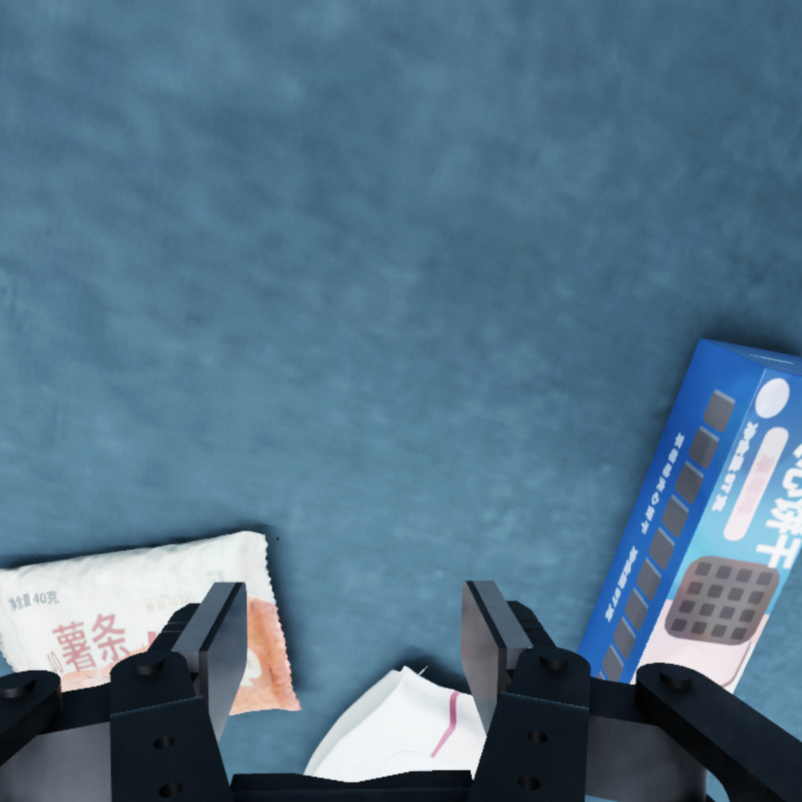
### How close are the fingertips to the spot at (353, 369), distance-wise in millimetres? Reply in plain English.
Looks like 146 mm.

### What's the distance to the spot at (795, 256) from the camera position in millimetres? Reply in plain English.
Around 271 mm.

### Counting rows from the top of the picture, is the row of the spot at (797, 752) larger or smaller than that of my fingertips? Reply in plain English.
The row number is larger for the spot at (797, 752).

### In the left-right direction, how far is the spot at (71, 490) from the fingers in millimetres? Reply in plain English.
About 129 mm to the left, I think.

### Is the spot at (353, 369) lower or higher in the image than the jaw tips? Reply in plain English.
In the image, the spot at (353, 369) appears higher than the jaw tips.

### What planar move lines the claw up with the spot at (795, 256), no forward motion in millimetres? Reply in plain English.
The move is 188 mm to the right and 103 mm up.

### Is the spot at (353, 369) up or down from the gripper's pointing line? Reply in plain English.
For pointing at the spot at (353, 369), the required vertical shift in gripper coordinates is up.

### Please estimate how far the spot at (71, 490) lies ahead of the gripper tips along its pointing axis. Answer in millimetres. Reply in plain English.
Close to 146 mm.

